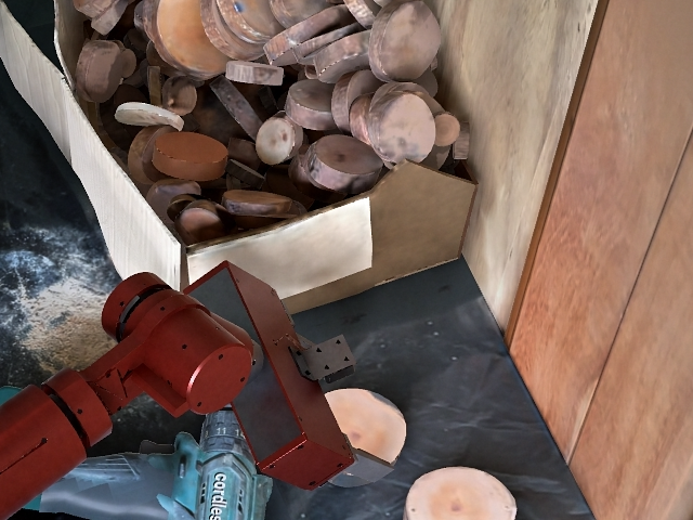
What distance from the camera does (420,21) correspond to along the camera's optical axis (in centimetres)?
151.7

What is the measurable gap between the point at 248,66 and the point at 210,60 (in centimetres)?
4.1

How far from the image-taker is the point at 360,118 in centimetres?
150.8

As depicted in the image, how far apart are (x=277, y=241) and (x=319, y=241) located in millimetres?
42

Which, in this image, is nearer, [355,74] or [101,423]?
[101,423]

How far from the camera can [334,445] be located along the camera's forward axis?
1.320m

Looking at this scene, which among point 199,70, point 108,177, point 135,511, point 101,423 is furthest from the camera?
point 199,70

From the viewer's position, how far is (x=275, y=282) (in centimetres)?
148.7

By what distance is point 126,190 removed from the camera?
1468mm

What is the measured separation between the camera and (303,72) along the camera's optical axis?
5.274 ft

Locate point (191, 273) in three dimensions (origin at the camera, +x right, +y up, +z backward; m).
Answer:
(-0.123, -0.011, -1.443)

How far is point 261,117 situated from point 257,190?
7.1cm

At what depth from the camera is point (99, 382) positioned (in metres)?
1.156

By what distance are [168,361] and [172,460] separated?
0.279 meters

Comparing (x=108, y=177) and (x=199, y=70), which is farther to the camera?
(x=199, y=70)

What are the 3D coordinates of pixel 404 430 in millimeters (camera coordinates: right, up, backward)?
(47, -139, -1489)

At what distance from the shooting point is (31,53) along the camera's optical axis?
5.084 ft
